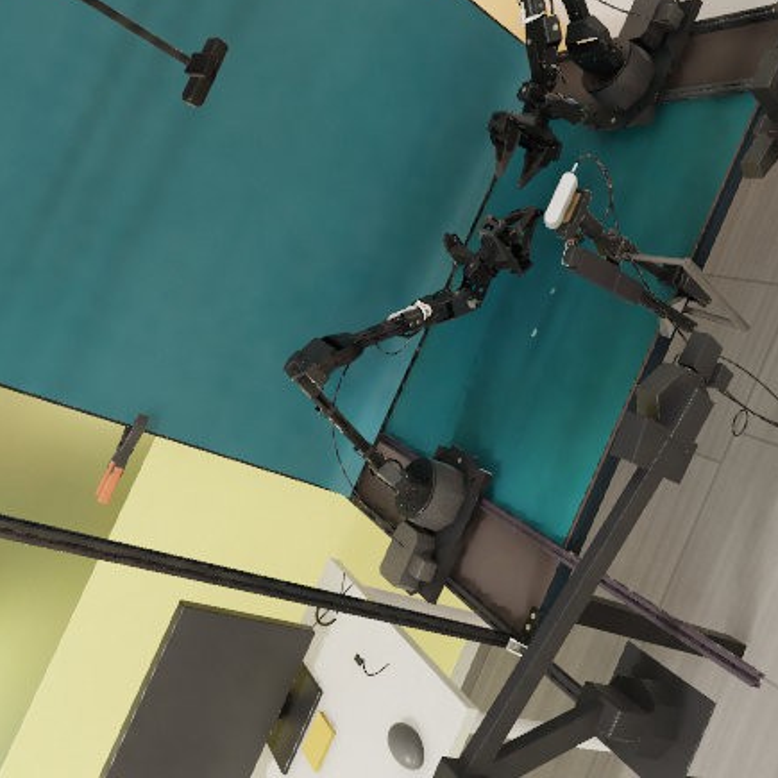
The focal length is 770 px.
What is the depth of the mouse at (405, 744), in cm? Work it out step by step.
Actual size: about 9.1 cm
Edges: (395, 724), (417, 768)
Apparent size = sqrt((417 - 395)^2 + (768 - 724)^2) = 49 px
Depth = focal length * actual size / apparent size = 770 * 9.1 / 49 = 143.0 cm
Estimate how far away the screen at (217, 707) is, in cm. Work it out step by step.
Actual size: about 38.0 cm
Edges: (145, 675), (300, 744)
Apparent size = sqrt((300 - 145)^2 + (744 - 675)^2) = 170 px
Depth = focal length * actual size / apparent size = 770 * 38.0 / 170 = 172.1 cm
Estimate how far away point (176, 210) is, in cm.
158.3
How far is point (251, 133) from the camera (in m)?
1.631
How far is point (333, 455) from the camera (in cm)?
186.7
